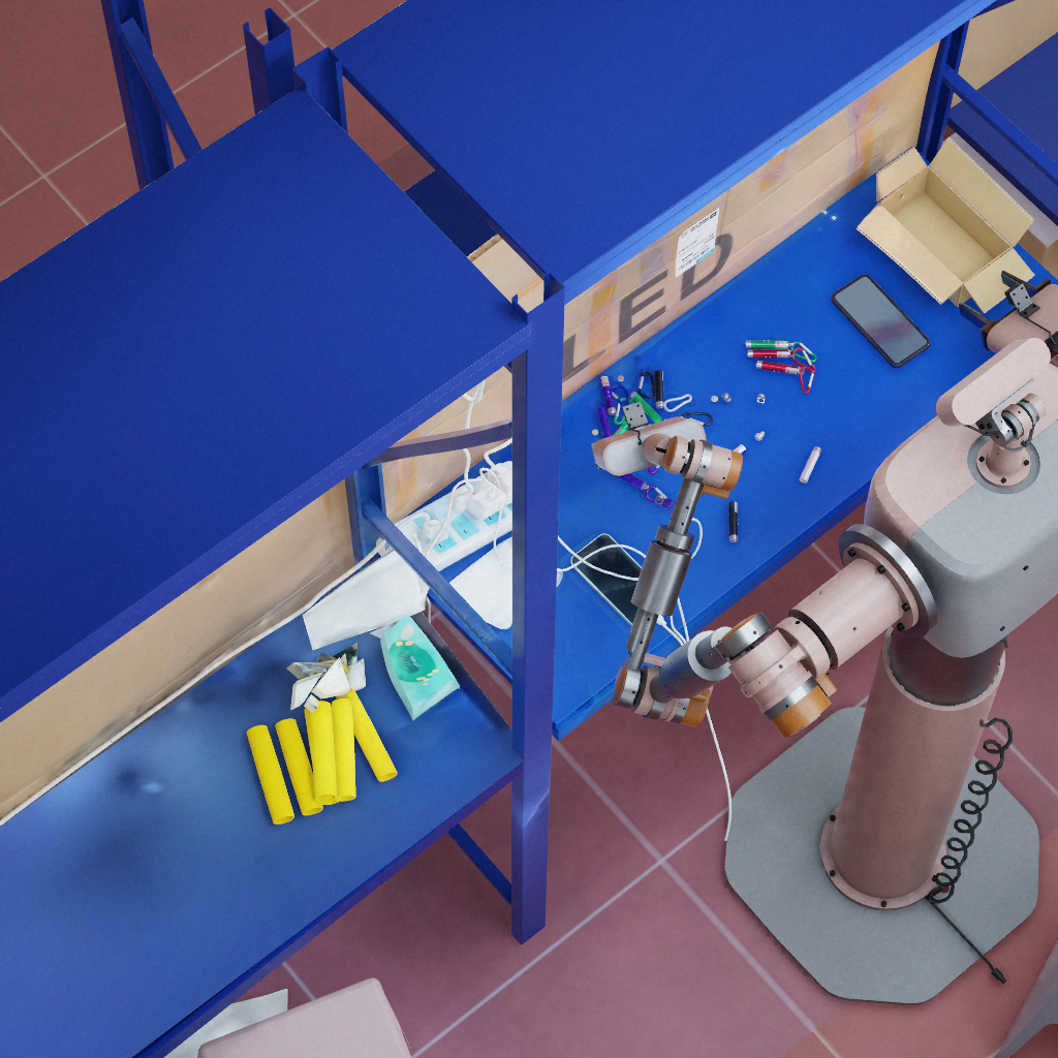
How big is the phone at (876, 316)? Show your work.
Real size ≈ 16.1 cm
Edge pixels: (846, 284), (914, 357)
Size in pixels = √((914 − 846)² + (357 − 284)²) = 100 px
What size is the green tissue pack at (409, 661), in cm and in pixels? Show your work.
Real size ≈ 12.5 cm
Edge pixels: (388, 630), (437, 703)
Size in pixels = √((437 − 388)² + (703 − 630)²) = 88 px
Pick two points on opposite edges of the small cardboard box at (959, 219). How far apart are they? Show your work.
Real size ≈ 19.9 cm
Edge pixels: (908, 273), (995, 182)
Size in pixels = √((995 − 908)² + (273 − 182)²) = 126 px
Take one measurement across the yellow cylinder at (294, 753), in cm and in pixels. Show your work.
Real size ≈ 14.4 cm
Edge pixels: (284, 719), (313, 813)
Size in pixels = √((313 − 284)² + (813 − 719)²) = 98 px
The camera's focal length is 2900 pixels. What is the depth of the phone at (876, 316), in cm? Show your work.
Distance from the camera = focal length × real size / size in pixels = 2900 × 16.1 / 100 = 466.9 cm
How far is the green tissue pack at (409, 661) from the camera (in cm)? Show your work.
Distance from the camera = focal length × real size / size in pixels = 2900 × 12.5 / 88 = 411.9 cm
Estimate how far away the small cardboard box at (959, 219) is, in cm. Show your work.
Distance from the camera = focal length × real size / size in pixels = 2900 × 19.9 / 126 = 458.0 cm
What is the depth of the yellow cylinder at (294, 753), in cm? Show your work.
Distance from the camera = focal length × real size / size in pixels = 2900 × 14.4 / 98 = 426.1 cm
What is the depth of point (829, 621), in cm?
360.9
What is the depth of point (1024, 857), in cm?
486.6
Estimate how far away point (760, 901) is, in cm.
482.8
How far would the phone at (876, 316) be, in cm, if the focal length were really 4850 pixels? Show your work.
Distance from the camera = focal length × real size / size in pixels = 4850 × 16.1 / 100 = 780.9 cm
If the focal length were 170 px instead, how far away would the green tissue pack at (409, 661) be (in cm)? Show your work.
Distance from the camera = focal length × real size / size in pixels = 170 × 12.5 / 88 = 24.1 cm
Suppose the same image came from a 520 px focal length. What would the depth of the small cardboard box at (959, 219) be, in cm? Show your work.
Distance from the camera = focal length × real size / size in pixels = 520 × 19.9 / 126 = 82.1 cm
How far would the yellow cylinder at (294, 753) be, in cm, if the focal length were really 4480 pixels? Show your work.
Distance from the camera = focal length × real size / size in pixels = 4480 × 14.4 / 98 = 658.3 cm
